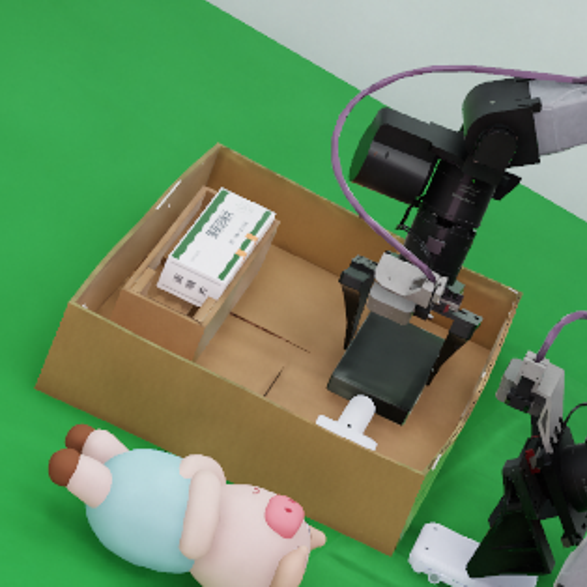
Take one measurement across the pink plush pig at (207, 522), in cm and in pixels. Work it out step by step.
Real span ≈ 21.5 cm
Opposite edges: (48, 471), (308, 555)
Span in pixels = √((308 - 48)² + (555 - 471)²) = 273 px
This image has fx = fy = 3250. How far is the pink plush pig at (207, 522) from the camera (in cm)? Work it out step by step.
Distance = focal length × real span / span in pixels = 3250 × 21.5 / 273 = 256.0 cm
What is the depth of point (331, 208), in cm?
313.1
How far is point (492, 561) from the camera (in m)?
2.731
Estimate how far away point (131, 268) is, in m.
2.990
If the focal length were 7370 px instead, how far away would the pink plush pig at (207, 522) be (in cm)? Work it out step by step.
Distance = focal length × real span / span in pixels = 7370 × 21.5 / 273 = 580.4 cm
